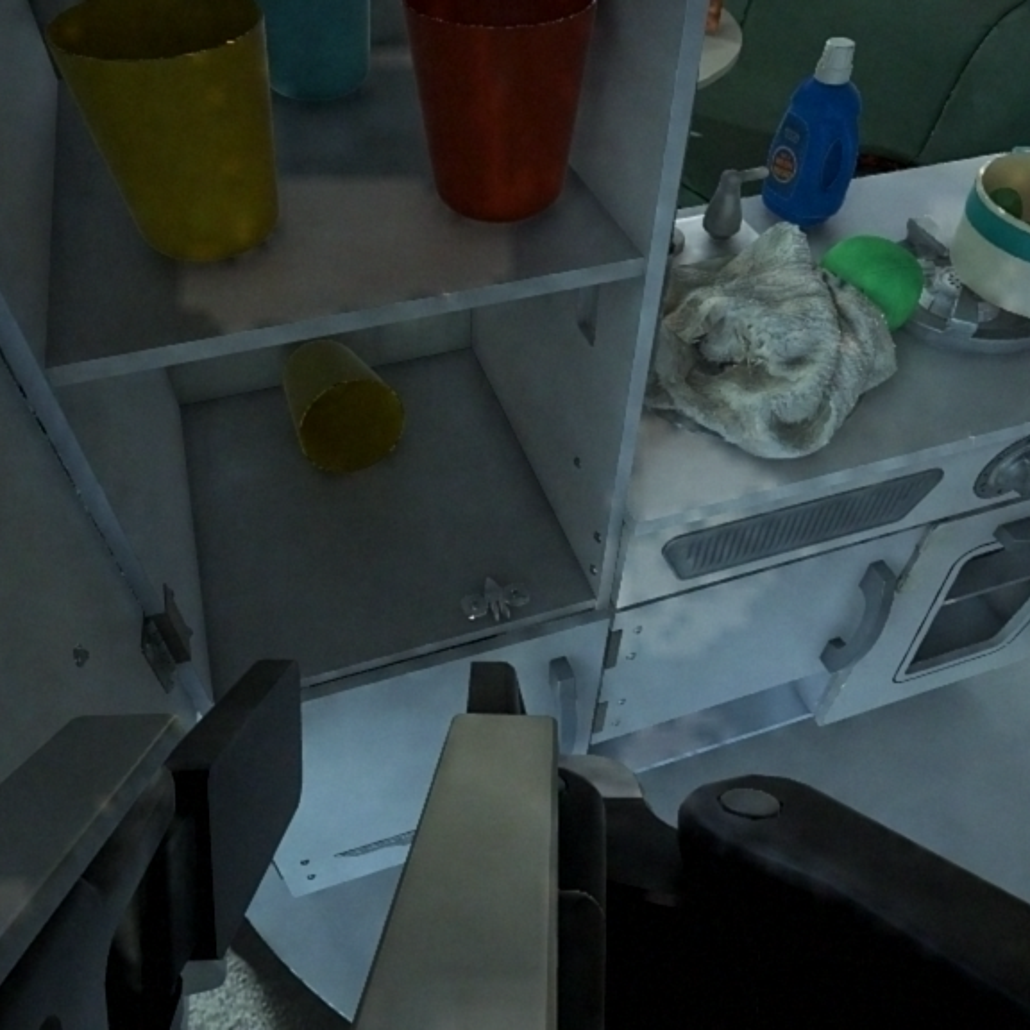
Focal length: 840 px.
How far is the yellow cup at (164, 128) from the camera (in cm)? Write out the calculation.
Actual size ≈ 6.5 cm
Edge pixels: (91, 135), (271, 120)
Apparent size = √((271 − 91)² + (135 − 120)²) = 181 px
Depth = focal length × actual size / apparent size = 840 × 6.5 / 181 = 30.2 cm
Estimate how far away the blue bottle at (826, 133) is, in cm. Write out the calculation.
Actual size ≈ 6.0 cm
Edge pixels: (782, 119), (857, 143)
Apparent size = √((857 − 782)² + (143 − 119)²) = 79 px
Depth = focal length × actual size / apparent size = 840 × 6.0 / 79 = 63.8 cm
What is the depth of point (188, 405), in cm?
65.9
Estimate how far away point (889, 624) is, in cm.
68.3
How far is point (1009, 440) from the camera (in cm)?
53.8
